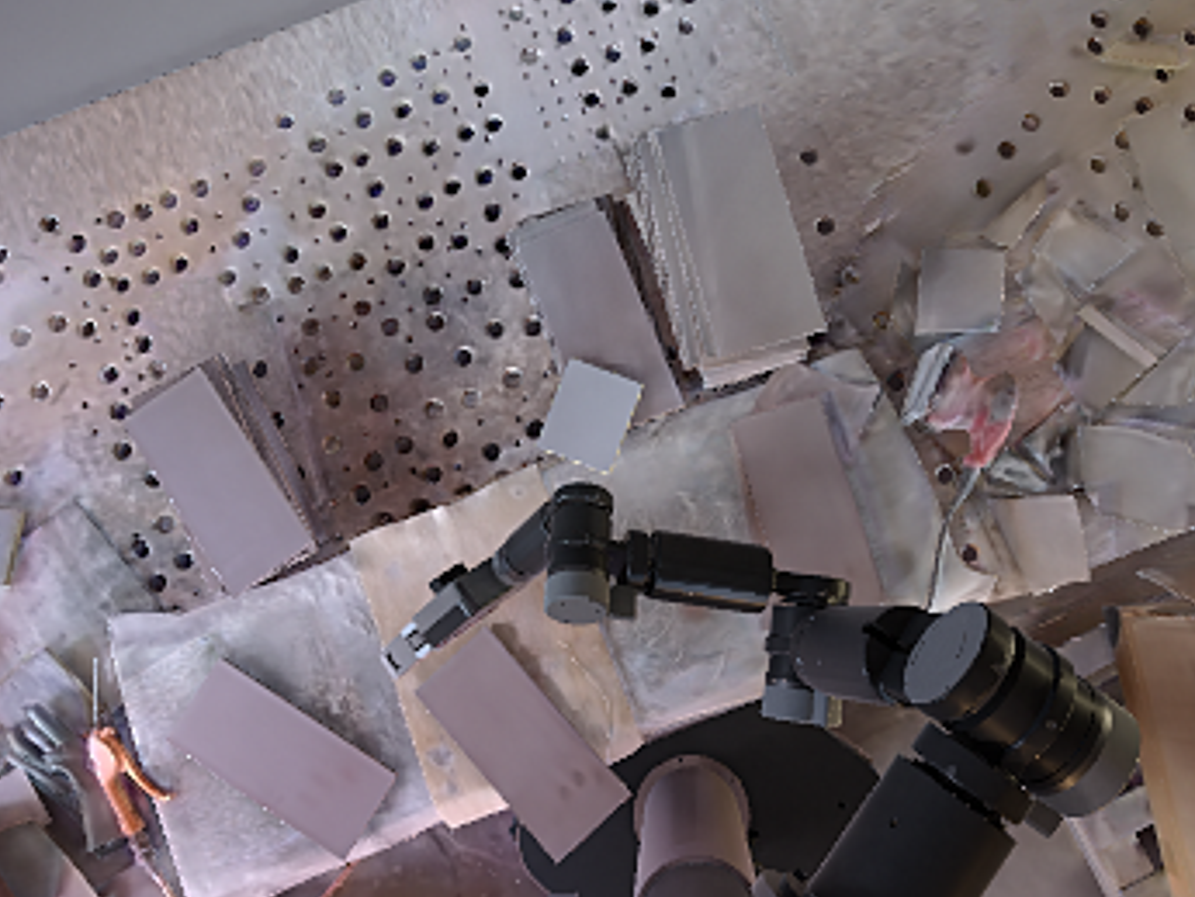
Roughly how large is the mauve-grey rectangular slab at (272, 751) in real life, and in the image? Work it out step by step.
Real size ≈ 27.0 cm
Edge pixels: (193, 699), (370, 817)
Size in the image = √((370 − 193)² + (817 − 699)²) = 213 px
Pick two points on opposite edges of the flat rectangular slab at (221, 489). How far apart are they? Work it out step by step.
Real size ≈ 26.9 cm
Edge pixels: (161, 395), (273, 569)
Size in the image = √((273 − 161)² + (569 − 395)²) = 207 px
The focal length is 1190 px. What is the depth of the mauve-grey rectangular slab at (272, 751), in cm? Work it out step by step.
Depth = focal length × real size / size in the image = 1190 × 27.0 / 213 = 150.8 cm
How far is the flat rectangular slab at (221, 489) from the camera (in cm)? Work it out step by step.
Depth = focal length × real size / size in the image = 1190 × 26.9 / 207 = 154.6 cm
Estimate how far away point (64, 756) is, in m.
1.521
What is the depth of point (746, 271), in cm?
133.5
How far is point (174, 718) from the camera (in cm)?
151.8
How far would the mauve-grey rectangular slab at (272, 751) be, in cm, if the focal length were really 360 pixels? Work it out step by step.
Depth = focal length × real size / size in the image = 360 × 27.0 / 213 = 45.6 cm
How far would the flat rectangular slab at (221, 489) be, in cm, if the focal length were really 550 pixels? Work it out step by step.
Depth = focal length × real size / size in the image = 550 × 26.9 / 207 = 71.5 cm
